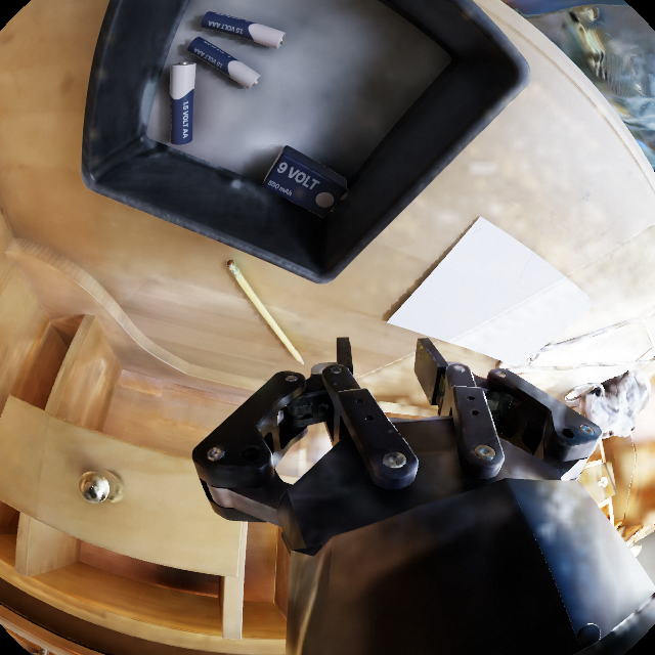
Find the depth of the white paper @ (494,276). Reply in plain English.
Approximately 23.6 cm.
The spot at (465,307) farther than the spot at (479,87) by? Reply in plain English.
Around 17.4 cm deeper.
Range to the yellow pencil @ (277,330)? Reply in plain English.
I'd estimate 30.8 cm.
Please identify which of the spot at (438,164) and the block battery @ (313,179) is nearest the camera. Reply in plain English.
Should be the spot at (438,164).
How far would I have to move to get from the white paper @ (494,276) to the block battery @ (313,179) in a straight line? Reply in plain English.
Just about 17.6 cm.
Work out how much farther the spot at (108,451) lies from the camera than the spot at (339,601) does. Reply in plain English.
by 12.8 cm
